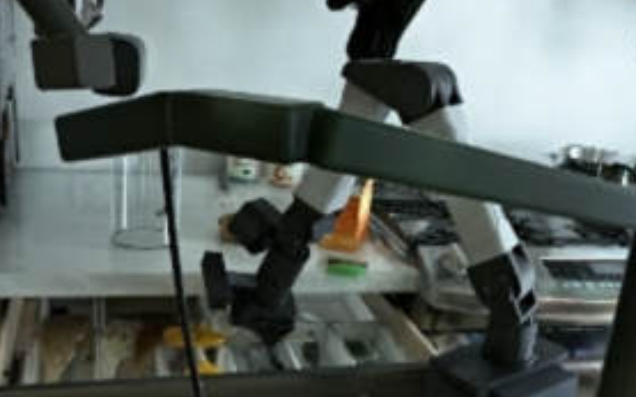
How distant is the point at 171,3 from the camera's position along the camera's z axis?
1.76m

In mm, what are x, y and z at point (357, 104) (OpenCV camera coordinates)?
(51, -120, 1027)

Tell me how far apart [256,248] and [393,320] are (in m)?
0.32

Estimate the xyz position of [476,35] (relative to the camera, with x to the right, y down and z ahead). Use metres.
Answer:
(0.388, -0.397, 1.942)

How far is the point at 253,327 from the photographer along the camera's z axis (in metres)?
1.20

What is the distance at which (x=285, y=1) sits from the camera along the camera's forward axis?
1.81 m

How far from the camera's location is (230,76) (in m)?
1.83

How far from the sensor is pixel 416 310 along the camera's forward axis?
1358 mm

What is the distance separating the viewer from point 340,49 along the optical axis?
187.2 centimetres

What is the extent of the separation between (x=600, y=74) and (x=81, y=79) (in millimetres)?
1836

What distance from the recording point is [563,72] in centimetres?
202.5

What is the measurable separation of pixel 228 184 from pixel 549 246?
719mm

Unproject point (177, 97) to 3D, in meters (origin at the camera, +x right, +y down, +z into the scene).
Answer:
(-0.063, -0.046, 0.376)

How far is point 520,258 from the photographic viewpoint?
3.264 feet

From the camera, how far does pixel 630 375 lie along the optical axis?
20.05 inches
